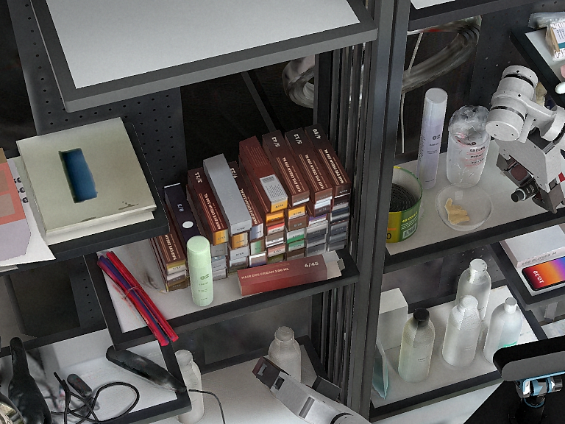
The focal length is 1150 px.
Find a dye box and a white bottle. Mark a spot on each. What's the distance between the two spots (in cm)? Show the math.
Dye box: at (224, 175), depth ≈ 242.0 cm
White bottle: at (498, 338), depth ≈ 298.0 cm
Offset in the image plane ≈ 79.1 cm
Depth offset = 298.0 - 242.0 = 56.0 cm
Distance = sqrt(offset in the image plane^2 + depth offset^2) = sqrt(79.1^2 + 56.0^2) = 96.9 cm
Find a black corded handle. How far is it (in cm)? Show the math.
Position in the image: (140, 368)
Edges: (107, 350), (186, 387)
Apparent size = sqrt((186 - 107)^2 + (387 - 350)^2) = 87 px
Physical size ≈ 21.1 cm
Depth = focal length * physical size / apparent size = 1150 * 21.1 / 87 = 278.9 cm
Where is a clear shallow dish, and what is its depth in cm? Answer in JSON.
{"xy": [468, 213], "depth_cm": 259.1}
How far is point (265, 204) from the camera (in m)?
2.382
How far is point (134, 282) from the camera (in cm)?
245.5
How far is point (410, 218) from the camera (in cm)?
249.8
